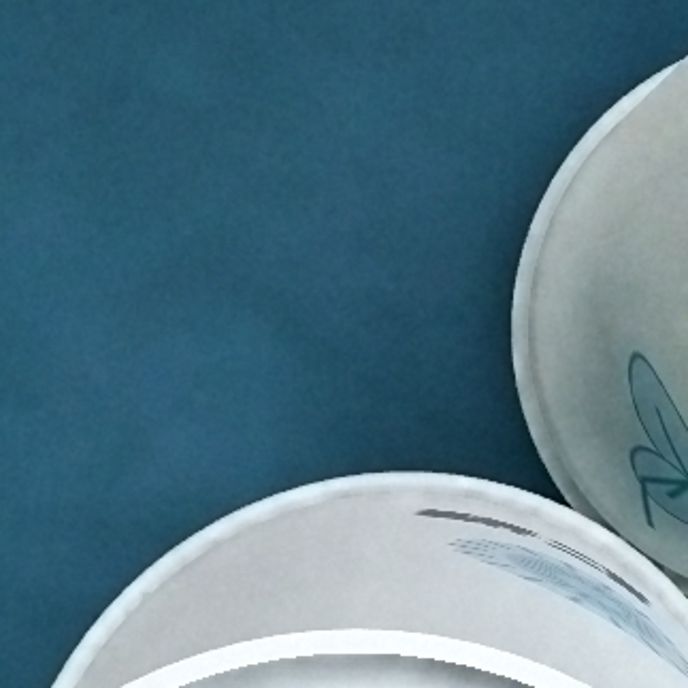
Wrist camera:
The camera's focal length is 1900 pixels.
The camera sees point (256, 152) at a depth of 24cm.
Point (145, 156) appears at a camera distance of 24cm.
From where the picture was taken, point (243, 18) is about 24cm away.
